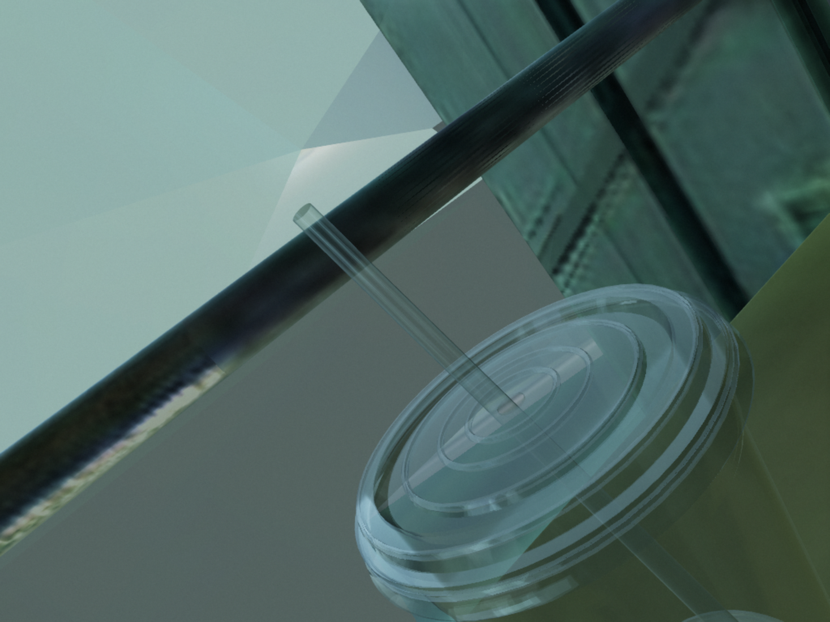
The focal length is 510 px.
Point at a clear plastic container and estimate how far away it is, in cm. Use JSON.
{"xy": [447, 550], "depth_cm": 8.3}
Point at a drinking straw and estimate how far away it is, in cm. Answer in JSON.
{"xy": [327, 237], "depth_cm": 11.9}
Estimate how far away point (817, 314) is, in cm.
25.7
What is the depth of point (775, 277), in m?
0.31
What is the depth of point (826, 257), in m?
0.29
